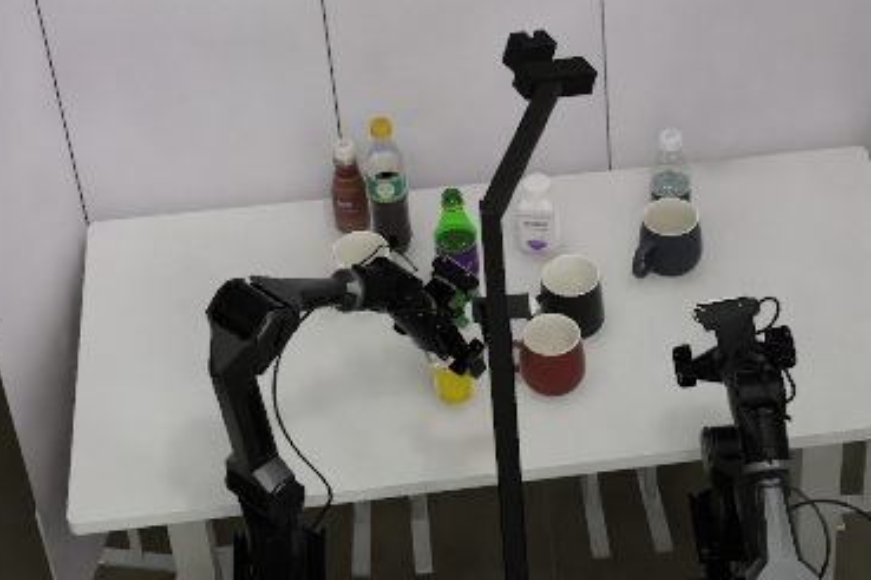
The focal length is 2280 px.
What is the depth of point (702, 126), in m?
3.447
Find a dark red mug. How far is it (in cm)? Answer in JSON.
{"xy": [555, 347], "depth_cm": 320.6}
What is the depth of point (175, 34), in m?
3.333
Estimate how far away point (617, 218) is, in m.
3.420
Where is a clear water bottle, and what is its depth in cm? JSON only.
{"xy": [662, 173], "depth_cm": 330.0}
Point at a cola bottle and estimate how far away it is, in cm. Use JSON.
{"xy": [390, 211], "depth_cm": 334.5}
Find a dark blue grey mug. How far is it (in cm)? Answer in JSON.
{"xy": [683, 251], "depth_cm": 326.7}
